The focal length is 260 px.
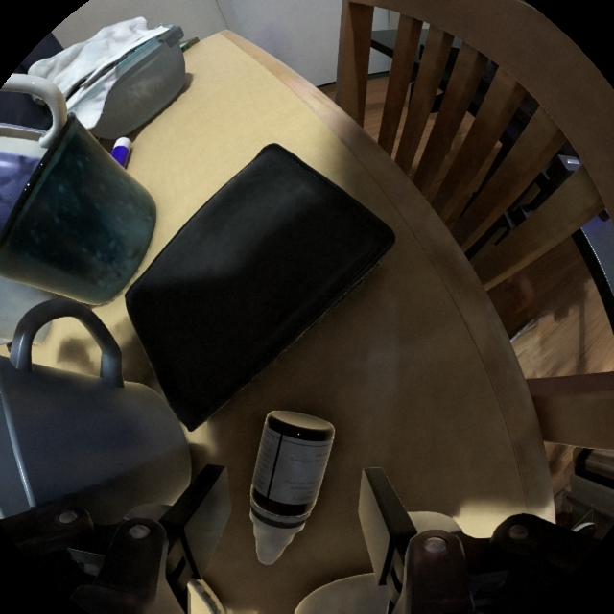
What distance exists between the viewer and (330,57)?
1058 mm

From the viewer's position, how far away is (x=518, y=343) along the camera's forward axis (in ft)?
2.438

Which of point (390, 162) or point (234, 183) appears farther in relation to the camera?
point (390, 162)

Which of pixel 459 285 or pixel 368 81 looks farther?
pixel 368 81

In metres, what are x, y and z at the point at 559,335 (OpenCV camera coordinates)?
(1.043, 0.117, 0.703)

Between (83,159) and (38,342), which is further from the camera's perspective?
(38,342)

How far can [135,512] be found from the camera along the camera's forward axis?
0.135ft

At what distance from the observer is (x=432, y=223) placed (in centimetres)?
11.4

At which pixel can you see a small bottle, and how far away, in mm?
[302, 467], 75 mm

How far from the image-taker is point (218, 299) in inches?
3.57

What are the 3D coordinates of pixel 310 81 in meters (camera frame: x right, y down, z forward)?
(0.021, -1.431, 1.205)

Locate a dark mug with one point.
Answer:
[52,227]

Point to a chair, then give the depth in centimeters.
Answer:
[539,231], 10.4 centimeters

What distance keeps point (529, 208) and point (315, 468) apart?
0.274 meters

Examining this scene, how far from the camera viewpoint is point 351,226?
83 millimetres

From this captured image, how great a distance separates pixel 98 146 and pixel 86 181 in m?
0.030

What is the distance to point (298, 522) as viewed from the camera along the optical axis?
0.076 meters

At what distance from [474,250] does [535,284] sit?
69.9 cm

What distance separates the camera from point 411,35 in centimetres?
13.2

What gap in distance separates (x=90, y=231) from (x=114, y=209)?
0.019 m

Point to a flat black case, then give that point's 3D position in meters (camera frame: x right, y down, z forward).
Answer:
(234, 318), at (-0.025, 0.004, 0.087)
